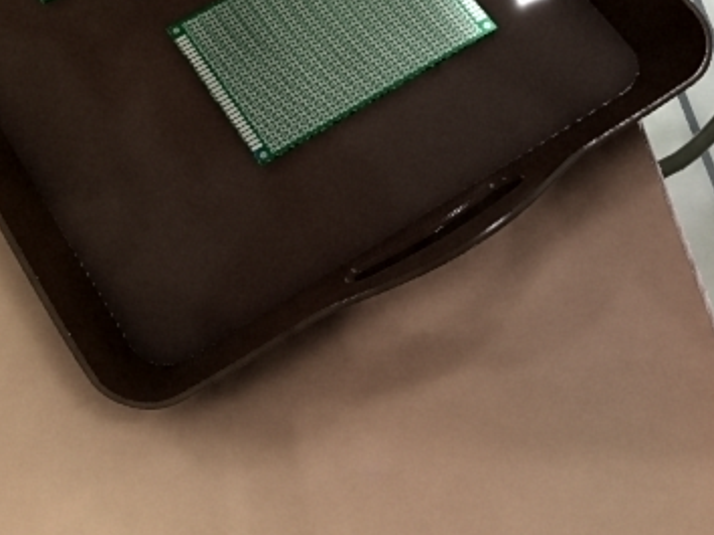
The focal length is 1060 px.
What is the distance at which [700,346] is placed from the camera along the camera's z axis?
412mm

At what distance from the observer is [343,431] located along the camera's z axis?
0.40 m

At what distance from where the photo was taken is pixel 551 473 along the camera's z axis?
15.54 inches

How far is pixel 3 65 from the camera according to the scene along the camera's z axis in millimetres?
457

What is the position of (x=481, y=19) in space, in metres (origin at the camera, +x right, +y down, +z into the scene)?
(0.054, -0.108, 0.461)

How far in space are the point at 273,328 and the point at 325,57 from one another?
0.421ft

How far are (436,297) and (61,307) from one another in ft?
0.47

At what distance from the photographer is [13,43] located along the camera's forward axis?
0.46 m

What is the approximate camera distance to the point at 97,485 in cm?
39.5

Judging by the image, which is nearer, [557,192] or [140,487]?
[140,487]

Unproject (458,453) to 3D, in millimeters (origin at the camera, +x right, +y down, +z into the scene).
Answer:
(38, 69, 398)

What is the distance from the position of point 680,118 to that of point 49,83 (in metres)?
0.35

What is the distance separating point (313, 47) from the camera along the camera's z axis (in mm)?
457

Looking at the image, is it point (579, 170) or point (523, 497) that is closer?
point (523, 497)

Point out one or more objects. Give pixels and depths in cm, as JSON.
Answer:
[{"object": "dark brown tray", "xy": [196, 233], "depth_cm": 42.8}, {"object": "green pcb", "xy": [317, 47], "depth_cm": 45.7}]

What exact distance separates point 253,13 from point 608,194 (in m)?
0.17

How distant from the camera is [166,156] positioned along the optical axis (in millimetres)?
441
